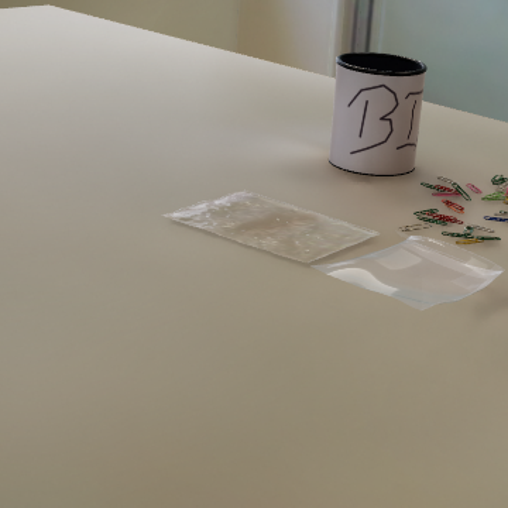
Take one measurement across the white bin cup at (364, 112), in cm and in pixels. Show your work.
True size ≈ 8.1 cm
Endpoints: (333, 109), (420, 119)
Size in pixels = sqrt((420 - 333)^2 + (119 - 109)^2) = 88 px
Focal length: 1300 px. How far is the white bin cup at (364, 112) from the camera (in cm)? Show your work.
Depth = focal length * true size / size in pixels = 1300 * 8.1 / 88 = 119.7 cm
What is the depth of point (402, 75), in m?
1.173
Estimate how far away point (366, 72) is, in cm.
116.9
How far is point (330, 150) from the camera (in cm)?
122.3
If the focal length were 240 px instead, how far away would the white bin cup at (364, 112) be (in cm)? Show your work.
Depth = focal length * true size / size in pixels = 240 * 8.1 / 88 = 22.1 cm
